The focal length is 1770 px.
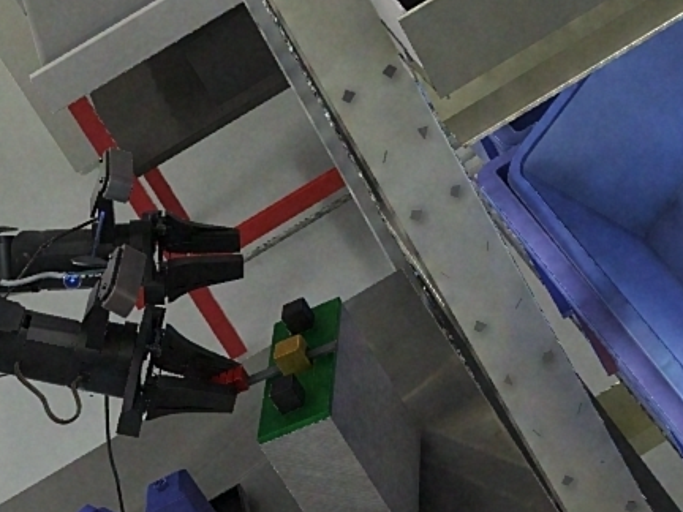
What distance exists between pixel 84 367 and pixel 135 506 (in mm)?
341

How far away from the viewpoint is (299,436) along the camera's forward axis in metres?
1.436

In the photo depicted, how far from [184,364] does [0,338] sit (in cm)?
16.0

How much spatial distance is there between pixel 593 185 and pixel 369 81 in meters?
0.414

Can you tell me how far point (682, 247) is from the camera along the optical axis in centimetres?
151.7

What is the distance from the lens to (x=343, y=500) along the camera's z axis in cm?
146.7

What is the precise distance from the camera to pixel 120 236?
1.634 metres

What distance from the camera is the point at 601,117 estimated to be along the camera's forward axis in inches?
59.04

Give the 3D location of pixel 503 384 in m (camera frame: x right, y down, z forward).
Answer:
(0.117, 0.093, 1.276)

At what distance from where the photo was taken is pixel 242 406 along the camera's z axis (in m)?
1.838

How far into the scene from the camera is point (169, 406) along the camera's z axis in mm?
1493

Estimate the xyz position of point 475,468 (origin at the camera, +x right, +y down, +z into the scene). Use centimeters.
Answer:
(11.7, 18.5, 155.0)

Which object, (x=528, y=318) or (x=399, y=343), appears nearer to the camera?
(x=528, y=318)

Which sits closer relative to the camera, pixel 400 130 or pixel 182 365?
pixel 400 130

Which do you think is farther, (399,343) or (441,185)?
(399,343)

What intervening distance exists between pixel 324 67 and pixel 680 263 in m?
0.479

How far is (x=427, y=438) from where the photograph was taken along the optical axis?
1.624 metres
